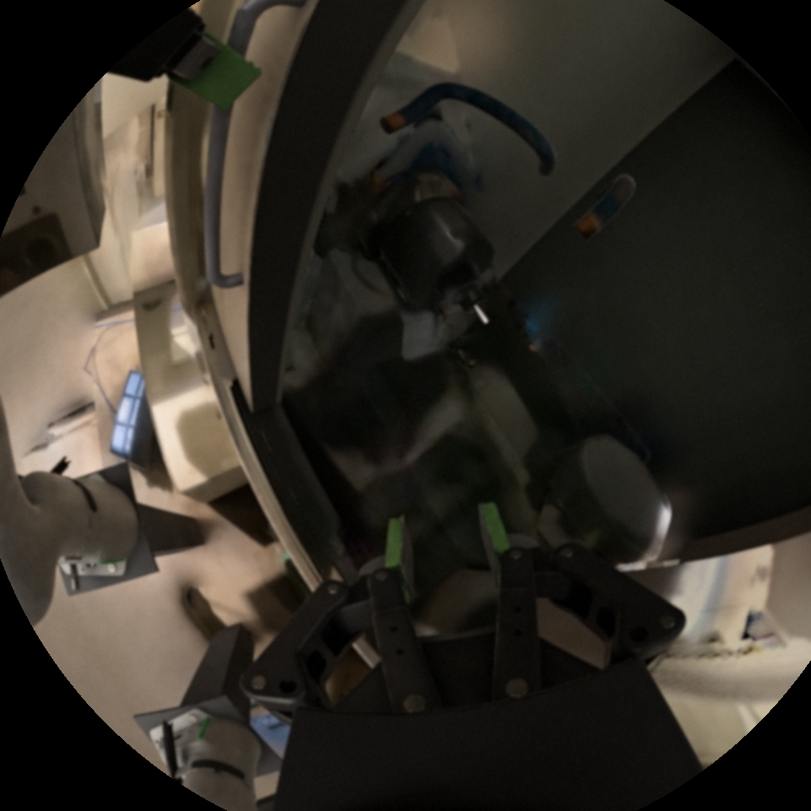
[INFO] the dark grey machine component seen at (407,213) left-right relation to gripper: left
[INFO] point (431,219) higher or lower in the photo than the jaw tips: higher
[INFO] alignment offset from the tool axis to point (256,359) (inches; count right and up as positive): -6.8, 2.8
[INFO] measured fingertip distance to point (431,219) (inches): 16.8
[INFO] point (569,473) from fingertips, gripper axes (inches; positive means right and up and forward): 10.1, -6.1, 13.1
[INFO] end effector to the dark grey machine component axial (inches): 13.8
